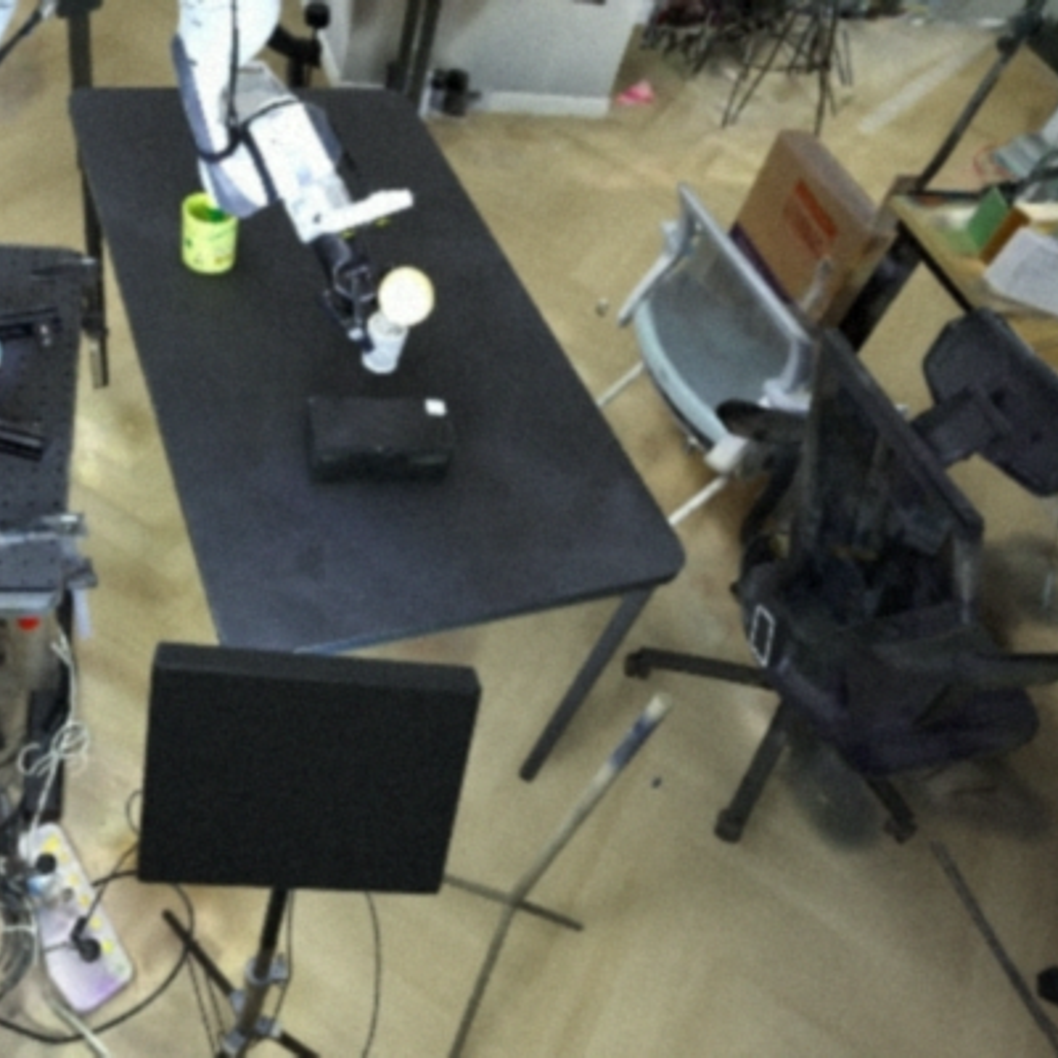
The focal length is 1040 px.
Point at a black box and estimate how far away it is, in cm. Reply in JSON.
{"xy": [358, 419], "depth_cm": 145.4}
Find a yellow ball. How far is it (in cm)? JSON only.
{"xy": [398, 300], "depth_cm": 134.2}
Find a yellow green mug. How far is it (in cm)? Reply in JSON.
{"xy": [199, 234], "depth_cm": 164.3}
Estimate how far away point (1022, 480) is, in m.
1.381
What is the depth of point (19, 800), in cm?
183.9
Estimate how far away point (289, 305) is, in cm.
169.3
